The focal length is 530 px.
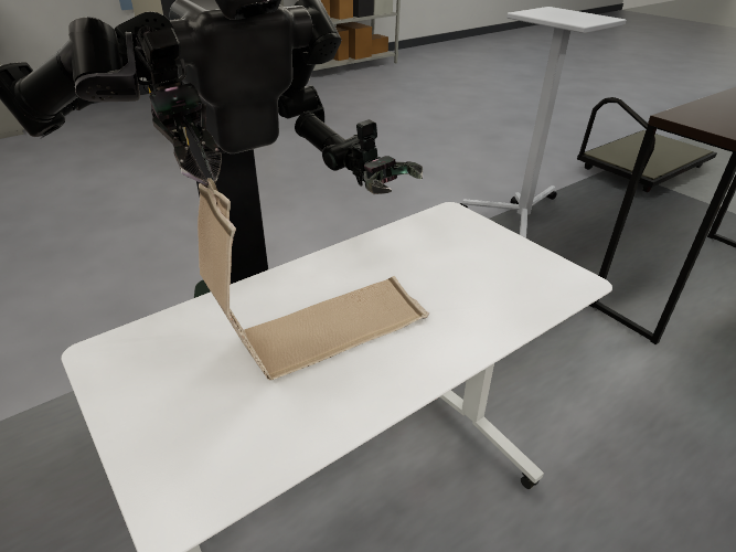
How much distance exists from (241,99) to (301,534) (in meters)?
1.278

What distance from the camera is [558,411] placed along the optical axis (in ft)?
6.732

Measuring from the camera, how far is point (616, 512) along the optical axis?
1717 millimetres

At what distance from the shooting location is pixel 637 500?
1.754 meters

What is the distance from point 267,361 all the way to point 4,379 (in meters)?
1.628

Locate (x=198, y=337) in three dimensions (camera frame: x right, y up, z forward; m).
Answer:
(-0.383, -0.138, 1.191)

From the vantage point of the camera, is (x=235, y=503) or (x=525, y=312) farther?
(x=525, y=312)

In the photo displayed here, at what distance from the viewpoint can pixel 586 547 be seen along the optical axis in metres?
1.624

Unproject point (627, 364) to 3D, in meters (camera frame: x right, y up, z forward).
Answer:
(1.082, -0.372, 2.264)

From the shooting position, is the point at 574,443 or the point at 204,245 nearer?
the point at 204,245

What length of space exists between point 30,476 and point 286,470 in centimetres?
135.9

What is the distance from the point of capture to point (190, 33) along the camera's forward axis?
1.217 metres

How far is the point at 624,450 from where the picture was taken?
75.23 inches

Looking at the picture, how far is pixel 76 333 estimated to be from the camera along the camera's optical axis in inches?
92.56

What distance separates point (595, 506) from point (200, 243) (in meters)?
1.507

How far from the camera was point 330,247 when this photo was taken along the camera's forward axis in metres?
1.504

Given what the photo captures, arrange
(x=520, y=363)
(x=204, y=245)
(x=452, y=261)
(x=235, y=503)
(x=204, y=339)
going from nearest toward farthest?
(x=235, y=503) < (x=204, y=245) < (x=204, y=339) < (x=452, y=261) < (x=520, y=363)

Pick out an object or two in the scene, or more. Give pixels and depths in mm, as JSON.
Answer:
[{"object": "long brown strip", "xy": [319, 327], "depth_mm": 1207}]
